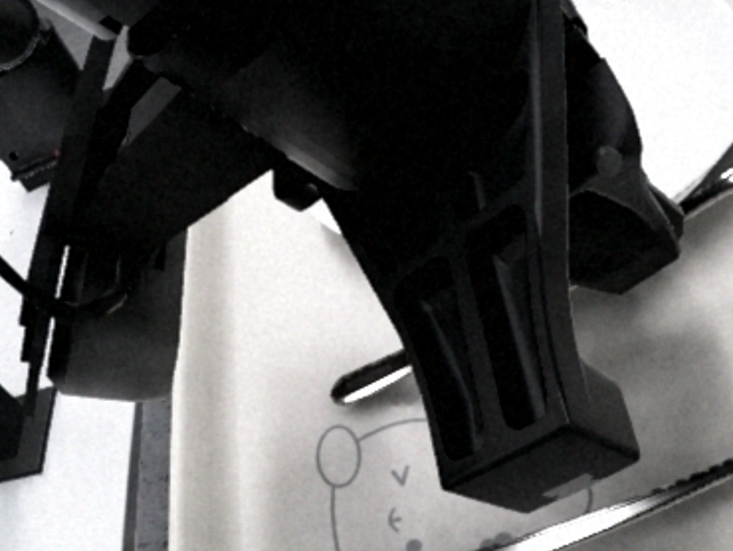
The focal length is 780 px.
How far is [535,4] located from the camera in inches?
4.71

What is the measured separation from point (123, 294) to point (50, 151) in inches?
19.51

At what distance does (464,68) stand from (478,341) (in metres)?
0.043

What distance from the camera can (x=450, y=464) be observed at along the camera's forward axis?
0.096 metres

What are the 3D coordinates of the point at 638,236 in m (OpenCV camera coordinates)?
(0.064, -0.008, 0.174)

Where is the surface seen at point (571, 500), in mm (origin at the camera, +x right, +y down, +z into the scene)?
(53, 59, 193)

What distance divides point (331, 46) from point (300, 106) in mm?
12

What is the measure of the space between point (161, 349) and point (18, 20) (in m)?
0.448

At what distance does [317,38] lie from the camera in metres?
0.105

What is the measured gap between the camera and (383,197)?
131mm

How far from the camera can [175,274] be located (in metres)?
0.157

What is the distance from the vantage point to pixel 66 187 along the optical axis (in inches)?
5.23

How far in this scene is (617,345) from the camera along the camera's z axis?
8.62 inches

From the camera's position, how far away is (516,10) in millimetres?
119

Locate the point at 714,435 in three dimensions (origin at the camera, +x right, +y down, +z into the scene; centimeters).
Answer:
(9.2, 4.4, 19.0)

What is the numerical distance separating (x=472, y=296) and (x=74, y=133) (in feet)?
0.237

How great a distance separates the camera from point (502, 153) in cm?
11.9
